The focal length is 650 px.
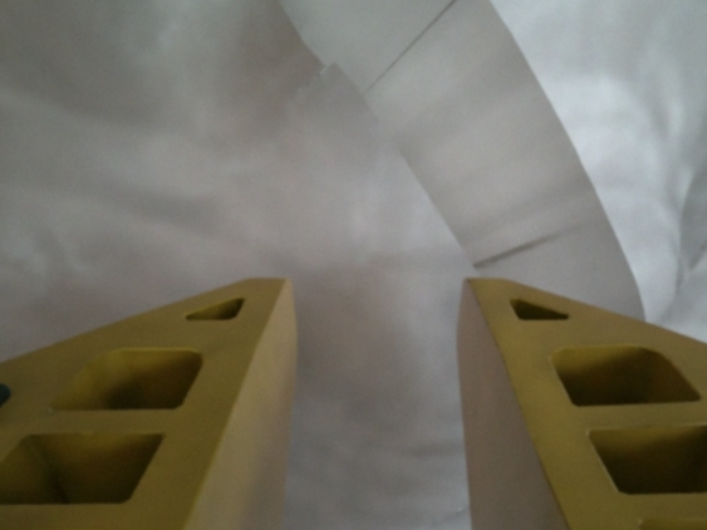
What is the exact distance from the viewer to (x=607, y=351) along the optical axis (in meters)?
0.063

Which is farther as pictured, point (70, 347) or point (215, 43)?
point (215, 43)

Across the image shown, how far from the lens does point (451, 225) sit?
5.39 inches

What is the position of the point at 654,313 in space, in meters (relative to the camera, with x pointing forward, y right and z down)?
(0.114, 0.053, 0.009)

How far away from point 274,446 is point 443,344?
0.038 metres

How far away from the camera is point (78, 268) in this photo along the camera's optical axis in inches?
5.01

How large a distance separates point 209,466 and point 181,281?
0.253 feet

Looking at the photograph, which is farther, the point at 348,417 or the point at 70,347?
the point at 348,417

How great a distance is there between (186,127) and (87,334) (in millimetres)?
64

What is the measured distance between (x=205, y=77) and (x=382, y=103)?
0.035 meters

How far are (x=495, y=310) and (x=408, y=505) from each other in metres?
0.060

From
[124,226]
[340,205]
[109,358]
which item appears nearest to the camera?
[109,358]

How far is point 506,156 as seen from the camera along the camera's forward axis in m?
0.116

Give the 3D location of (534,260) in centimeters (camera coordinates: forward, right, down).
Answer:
(12.4, 3.5, -0.1)

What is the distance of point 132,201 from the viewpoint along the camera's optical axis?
126mm

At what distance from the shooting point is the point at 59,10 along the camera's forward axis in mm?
129

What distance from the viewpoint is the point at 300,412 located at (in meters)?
0.111

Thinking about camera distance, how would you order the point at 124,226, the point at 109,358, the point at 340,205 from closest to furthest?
the point at 109,358, the point at 340,205, the point at 124,226

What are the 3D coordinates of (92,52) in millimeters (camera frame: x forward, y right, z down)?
(128, -50, -41)

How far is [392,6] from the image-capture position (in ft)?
0.382

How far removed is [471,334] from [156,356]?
3.6 cm

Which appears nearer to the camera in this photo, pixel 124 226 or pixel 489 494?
pixel 489 494

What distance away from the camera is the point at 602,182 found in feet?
0.349
